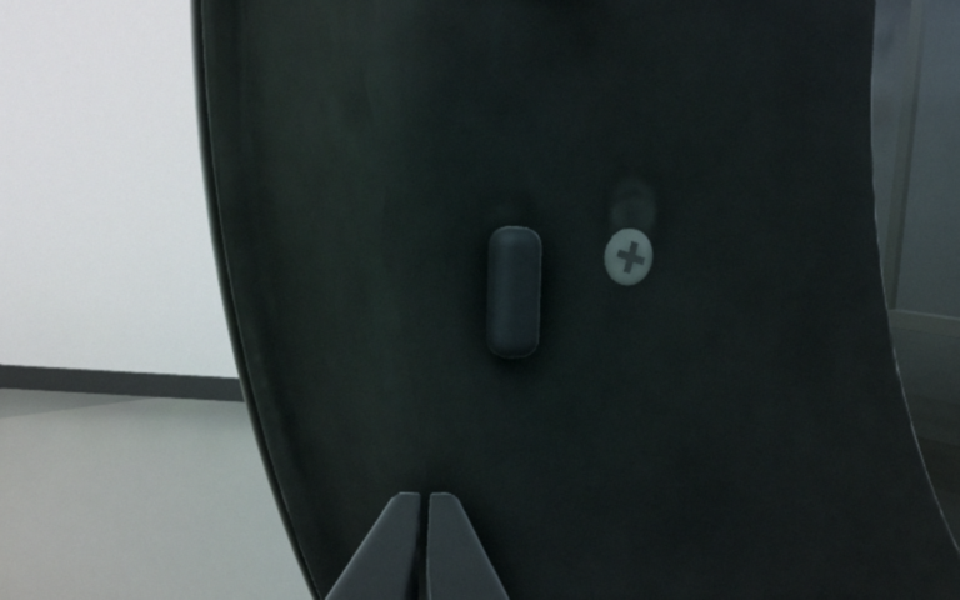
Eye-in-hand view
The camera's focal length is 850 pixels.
Q: left shift needed to align gripper with the point at 728,275?
A: no
Q: Could you tell me how far to the left or right the point at 908,541 is from the fingers? Say it as you would aloud.
A: right by seventy-five millimetres
Q: What's the left/right, up/down, in/out move that gets the jaws onto the point at 563,480? Say it as you would aloud.
A: right by eighteen millimetres / up by four millimetres / forward by five millimetres
Q: Along the approach axis, how far is the point at 728,275 ahead of the jaws? Say it as you would aloud.
A: twenty-two millimetres
Q: Along the tool's pointing axis, how far past the tip is the point at 908,541? Say it as you would aloud.
A: eighteen millimetres
Q: Where is the point at 728,275 vertically relative to where my hand is pointing, in the wrist camera image? Say it as you would aloud.
A: up by twenty-five millimetres
